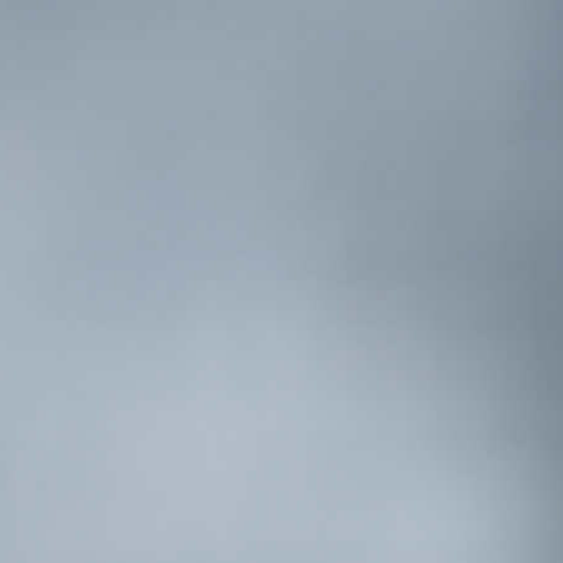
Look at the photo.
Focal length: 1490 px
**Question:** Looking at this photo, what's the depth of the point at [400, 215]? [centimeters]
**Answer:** 7.6

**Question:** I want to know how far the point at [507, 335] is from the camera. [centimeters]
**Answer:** 7.8

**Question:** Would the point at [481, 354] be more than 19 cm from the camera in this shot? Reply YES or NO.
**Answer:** NO

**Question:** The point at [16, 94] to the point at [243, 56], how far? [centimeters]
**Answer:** 1.1

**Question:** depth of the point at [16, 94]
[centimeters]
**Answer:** 7.4

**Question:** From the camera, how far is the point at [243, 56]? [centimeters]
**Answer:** 7.3

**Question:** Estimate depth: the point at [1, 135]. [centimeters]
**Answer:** 7.5

